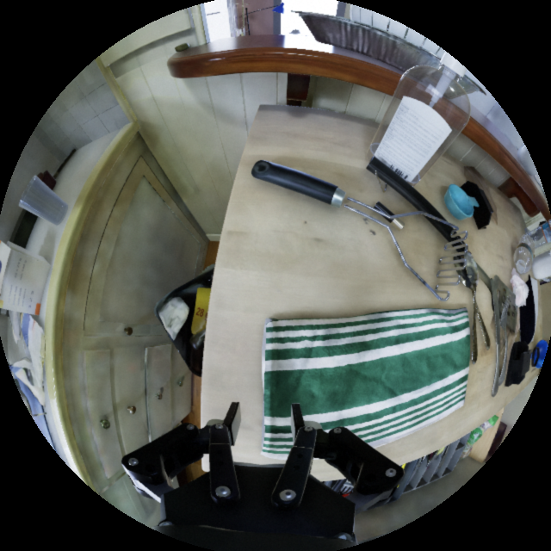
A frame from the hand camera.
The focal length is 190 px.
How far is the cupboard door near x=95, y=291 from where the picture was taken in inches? 13.9
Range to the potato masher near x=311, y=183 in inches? 8.4
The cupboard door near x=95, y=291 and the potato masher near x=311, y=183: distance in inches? 21.9
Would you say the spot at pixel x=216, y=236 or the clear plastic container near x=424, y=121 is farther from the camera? spot at pixel x=216, y=236
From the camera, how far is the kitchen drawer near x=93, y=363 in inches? 12.5
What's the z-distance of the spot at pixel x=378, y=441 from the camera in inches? 6.1
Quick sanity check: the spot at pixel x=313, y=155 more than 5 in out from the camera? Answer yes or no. yes
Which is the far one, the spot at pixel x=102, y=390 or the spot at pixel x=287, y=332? spot at pixel x=102, y=390
